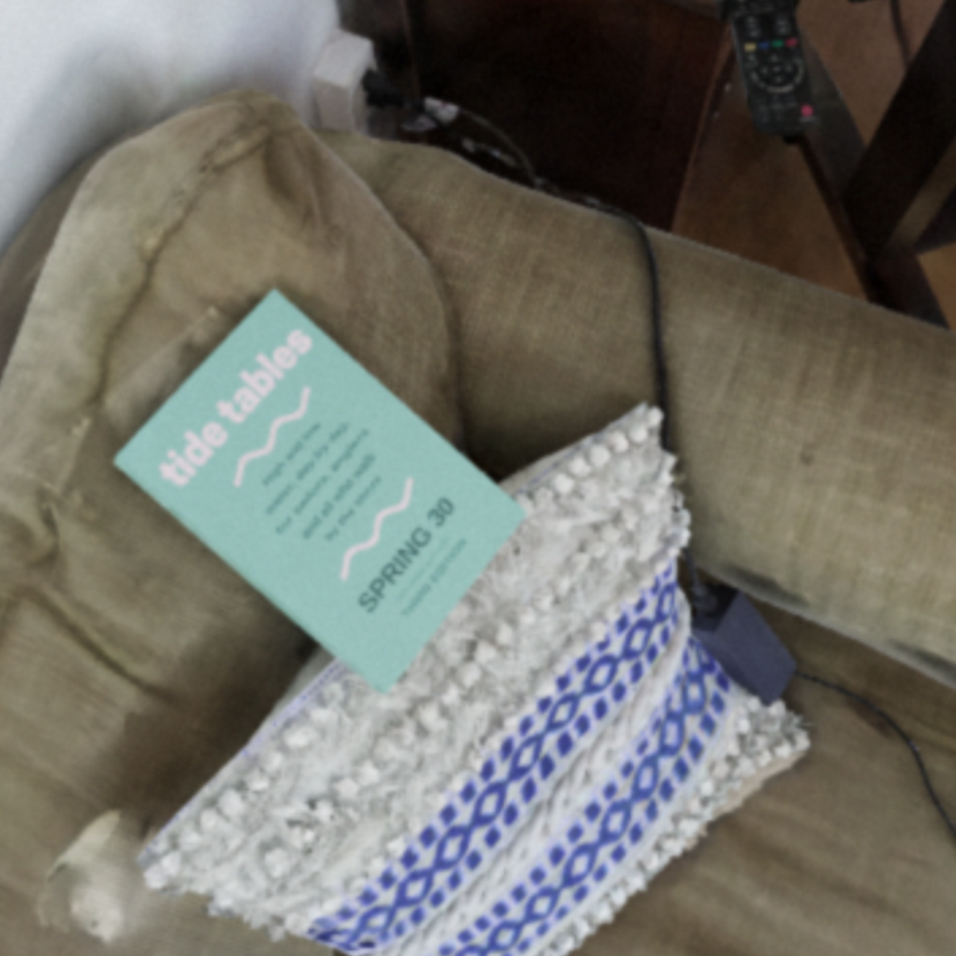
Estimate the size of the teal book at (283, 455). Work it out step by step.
Actual span ≈ 23.6 cm
Edges: (192, 374), (454, 606)
Span in pixels = √((454 - 192)² + (606 - 374)²) = 350 px
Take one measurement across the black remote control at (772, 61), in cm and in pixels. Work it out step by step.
Actual span ≈ 5.1 cm
Edges: (739, 69), (803, 54)
Span in pixels = √((803 - 739)² + (69 - 54)²) = 66 px
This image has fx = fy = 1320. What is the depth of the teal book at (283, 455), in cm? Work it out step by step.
Depth = focal length · actual span / span in pixels = 1320 · 23.6 / 350 = 89.0 cm
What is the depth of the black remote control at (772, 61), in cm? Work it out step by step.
Depth = focal length · actual span / span in pixels = 1320 · 5.1 / 66 = 102.0 cm
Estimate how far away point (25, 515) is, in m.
0.889
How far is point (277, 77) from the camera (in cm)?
143.9
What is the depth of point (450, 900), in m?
0.959
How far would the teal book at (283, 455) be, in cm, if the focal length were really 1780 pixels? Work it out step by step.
Depth = focal length · actual span / span in pixels = 1780 · 23.6 / 350 = 120.0 cm
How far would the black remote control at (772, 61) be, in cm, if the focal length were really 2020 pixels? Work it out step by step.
Depth = focal length · actual span / span in pixels = 2020 · 5.1 / 66 = 156.1 cm
